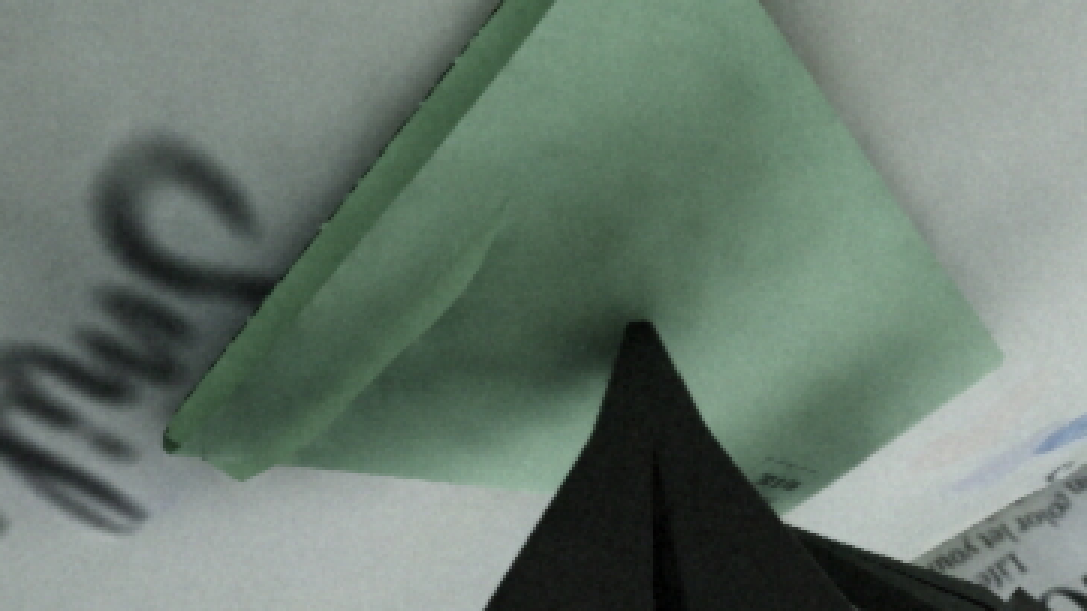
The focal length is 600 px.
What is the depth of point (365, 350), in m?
0.088
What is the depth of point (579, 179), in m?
0.082
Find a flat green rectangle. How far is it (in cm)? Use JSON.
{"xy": [534, 269], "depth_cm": 9.2}
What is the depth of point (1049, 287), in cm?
19.3
